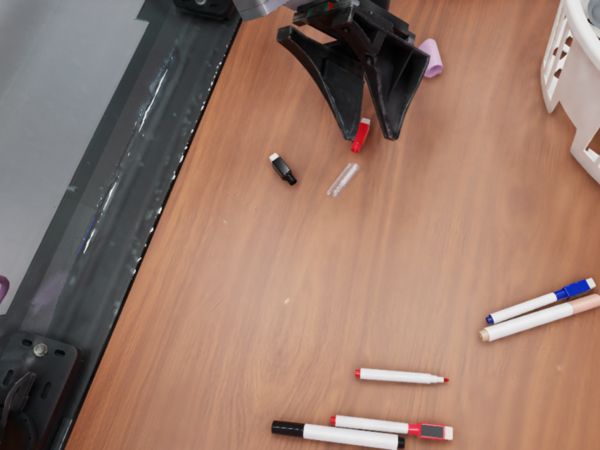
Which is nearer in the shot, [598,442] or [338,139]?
[598,442]

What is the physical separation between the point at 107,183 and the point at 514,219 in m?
0.446

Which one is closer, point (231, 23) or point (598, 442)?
point (598, 442)

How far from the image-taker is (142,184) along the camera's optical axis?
62.2 cm

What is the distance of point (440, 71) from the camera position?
0.634 metres

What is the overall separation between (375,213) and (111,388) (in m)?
0.320

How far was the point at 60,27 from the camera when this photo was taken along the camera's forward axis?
0.706m

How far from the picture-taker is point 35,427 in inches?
20.27

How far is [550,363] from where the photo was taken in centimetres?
51.9

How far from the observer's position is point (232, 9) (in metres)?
0.694

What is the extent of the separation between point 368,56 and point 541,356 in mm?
326

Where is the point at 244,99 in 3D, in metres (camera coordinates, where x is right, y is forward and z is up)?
(-0.065, 0.654, 0.148)

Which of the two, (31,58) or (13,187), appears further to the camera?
(31,58)

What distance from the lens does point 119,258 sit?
1.949ft

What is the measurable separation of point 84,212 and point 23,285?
0.318ft

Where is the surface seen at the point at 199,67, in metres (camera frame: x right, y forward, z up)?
(-0.121, 0.671, 0.190)

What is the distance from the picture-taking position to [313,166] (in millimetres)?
615
